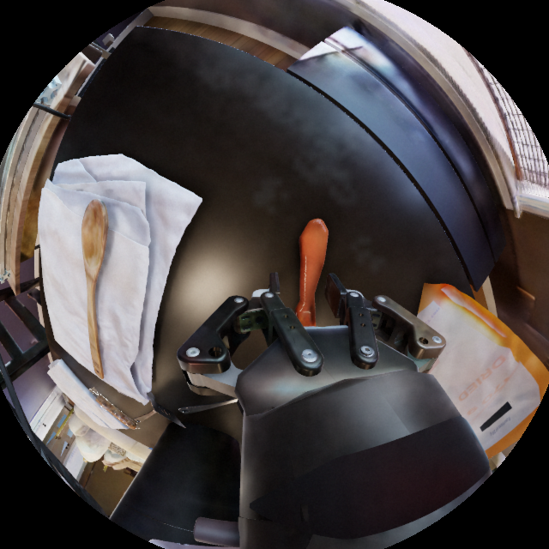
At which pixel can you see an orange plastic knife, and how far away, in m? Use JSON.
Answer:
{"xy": [315, 263], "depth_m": 0.170}

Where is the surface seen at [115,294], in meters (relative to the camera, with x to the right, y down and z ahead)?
(-0.176, 0.022, 0.177)

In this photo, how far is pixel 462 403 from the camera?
4.21 inches

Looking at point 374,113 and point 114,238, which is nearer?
point 114,238

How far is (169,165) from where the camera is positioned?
0.14m

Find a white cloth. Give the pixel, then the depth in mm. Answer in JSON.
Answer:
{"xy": [71, 381], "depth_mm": 271}

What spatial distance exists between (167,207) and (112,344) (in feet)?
0.71

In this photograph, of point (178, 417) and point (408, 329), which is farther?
point (178, 417)

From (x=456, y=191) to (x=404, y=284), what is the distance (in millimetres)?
546

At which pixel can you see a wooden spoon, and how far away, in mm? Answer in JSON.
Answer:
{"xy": [99, 217], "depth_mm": 137}

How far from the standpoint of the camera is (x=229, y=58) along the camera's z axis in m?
0.10

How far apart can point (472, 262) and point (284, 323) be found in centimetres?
82.8

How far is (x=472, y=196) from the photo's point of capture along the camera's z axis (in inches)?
16.14

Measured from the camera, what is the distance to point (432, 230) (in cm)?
16.4

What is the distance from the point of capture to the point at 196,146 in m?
0.14

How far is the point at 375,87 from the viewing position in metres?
0.32

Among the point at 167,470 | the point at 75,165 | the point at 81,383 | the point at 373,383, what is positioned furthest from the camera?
the point at 81,383

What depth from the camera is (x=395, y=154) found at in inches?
15.44

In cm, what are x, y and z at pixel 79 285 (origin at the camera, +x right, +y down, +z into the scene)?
(-24.7, 1.4, 17.3)

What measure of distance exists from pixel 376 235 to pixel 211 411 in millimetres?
350
